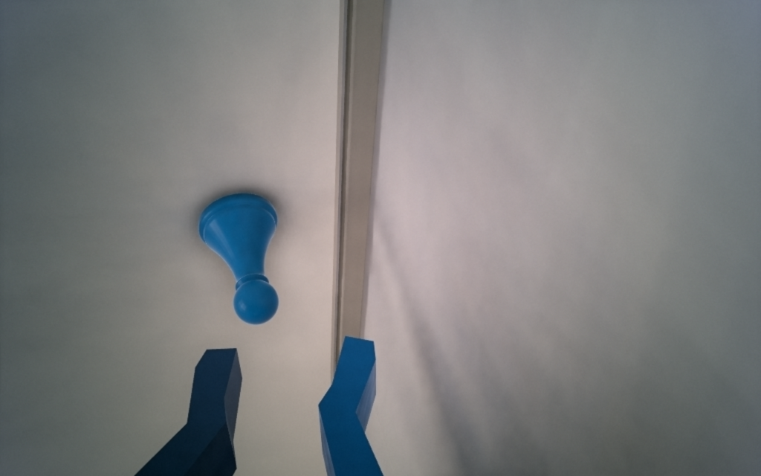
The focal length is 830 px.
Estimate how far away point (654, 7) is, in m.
0.060
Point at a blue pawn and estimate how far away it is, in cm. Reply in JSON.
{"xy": [236, 230], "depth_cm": 14.7}
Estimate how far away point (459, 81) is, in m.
0.103
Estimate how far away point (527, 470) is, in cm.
10.4
